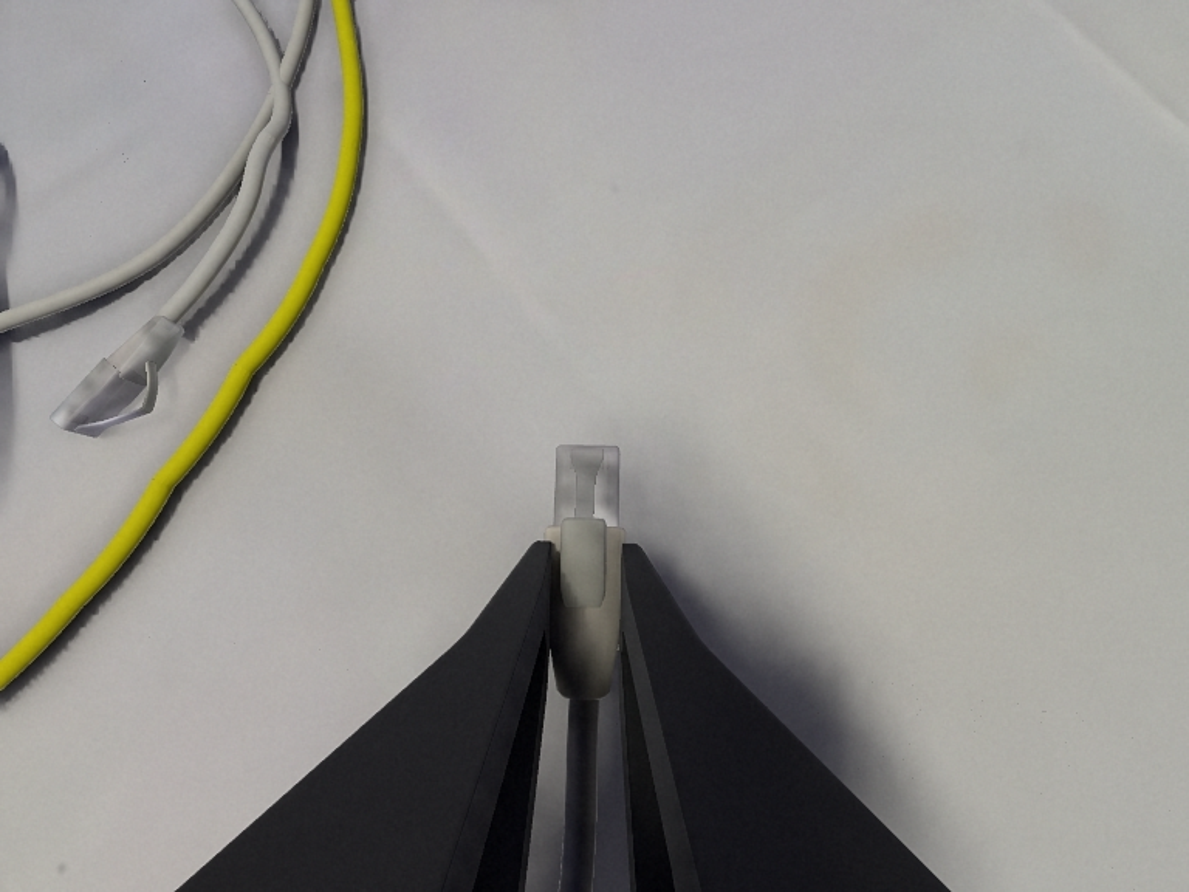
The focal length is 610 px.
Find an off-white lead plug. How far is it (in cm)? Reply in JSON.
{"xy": [585, 672], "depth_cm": 10.3}
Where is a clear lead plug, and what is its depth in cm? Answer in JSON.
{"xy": [81, 408], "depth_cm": 16.5}
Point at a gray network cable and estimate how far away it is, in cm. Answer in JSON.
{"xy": [584, 784], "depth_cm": 10.2}
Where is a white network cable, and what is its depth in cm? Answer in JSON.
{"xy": [172, 305], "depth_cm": 17.3}
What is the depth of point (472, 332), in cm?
18.0
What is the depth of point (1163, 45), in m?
0.19
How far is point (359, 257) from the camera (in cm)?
18.6
